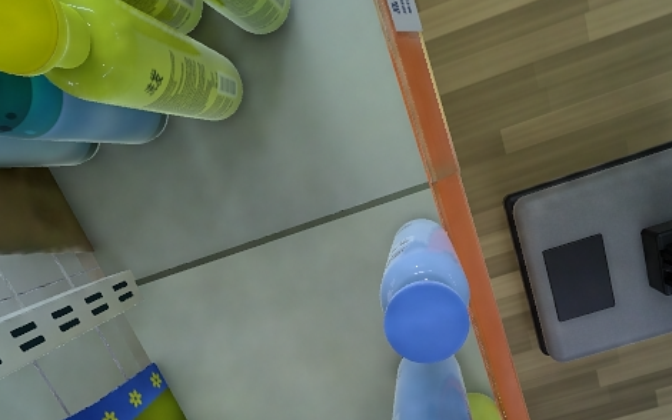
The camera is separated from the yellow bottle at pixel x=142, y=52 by twenty-six centimetres.
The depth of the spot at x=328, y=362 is forty-one centimetres.
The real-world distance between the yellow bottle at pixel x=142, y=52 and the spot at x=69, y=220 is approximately twenty-three centimetres.
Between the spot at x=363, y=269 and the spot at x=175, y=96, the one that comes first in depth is the spot at x=175, y=96.
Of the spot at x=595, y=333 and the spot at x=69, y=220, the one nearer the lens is the spot at x=69, y=220.
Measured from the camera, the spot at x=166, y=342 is forty-three centimetres away.
